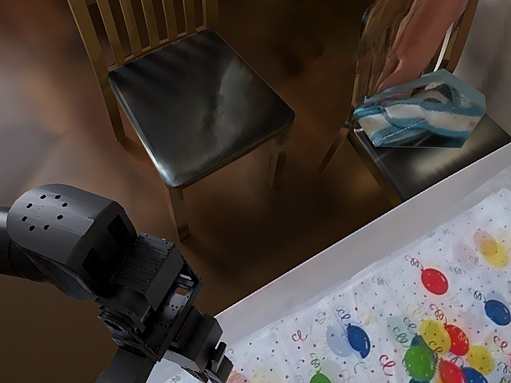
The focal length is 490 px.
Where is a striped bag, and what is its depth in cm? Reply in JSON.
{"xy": [432, 108], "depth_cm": 124.2}
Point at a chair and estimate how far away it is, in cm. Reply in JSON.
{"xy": [213, 109], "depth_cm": 132.8}
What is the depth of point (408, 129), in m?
1.24
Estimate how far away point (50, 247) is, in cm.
44.9
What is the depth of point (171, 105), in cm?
132.6
